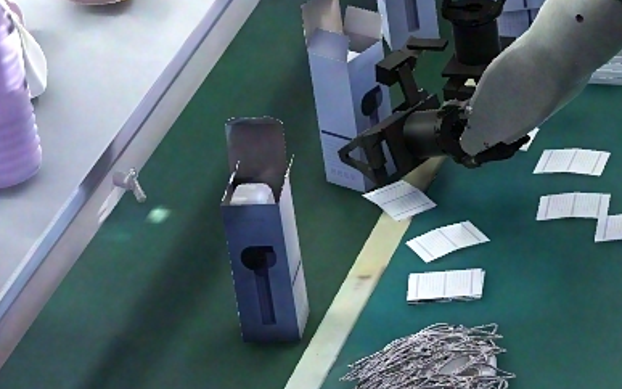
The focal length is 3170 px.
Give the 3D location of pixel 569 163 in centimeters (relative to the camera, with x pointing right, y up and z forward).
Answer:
(31.8, 3.9, 390.0)

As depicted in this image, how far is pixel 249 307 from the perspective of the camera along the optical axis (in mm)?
3623

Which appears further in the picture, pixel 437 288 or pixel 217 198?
pixel 217 198

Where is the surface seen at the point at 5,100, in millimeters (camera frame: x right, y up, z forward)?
(-286, 88, 2969)

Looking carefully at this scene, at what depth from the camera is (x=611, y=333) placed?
3559 mm

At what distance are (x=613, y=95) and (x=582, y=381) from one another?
2.180 feet

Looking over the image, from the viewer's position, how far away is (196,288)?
3770 mm

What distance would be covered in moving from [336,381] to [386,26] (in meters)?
0.823

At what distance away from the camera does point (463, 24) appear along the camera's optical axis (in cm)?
389.2

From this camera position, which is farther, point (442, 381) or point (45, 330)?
point (45, 330)

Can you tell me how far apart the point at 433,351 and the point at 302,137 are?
2.073 ft

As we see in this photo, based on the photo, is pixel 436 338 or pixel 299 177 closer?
pixel 436 338

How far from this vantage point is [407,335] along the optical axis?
11.854 ft

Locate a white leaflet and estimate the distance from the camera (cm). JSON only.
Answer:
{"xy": [582, 166], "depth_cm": 389.2}

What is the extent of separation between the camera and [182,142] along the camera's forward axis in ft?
13.450

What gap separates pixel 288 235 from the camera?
3.590 meters

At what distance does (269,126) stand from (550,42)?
332 mm

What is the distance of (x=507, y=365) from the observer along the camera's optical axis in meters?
3.530
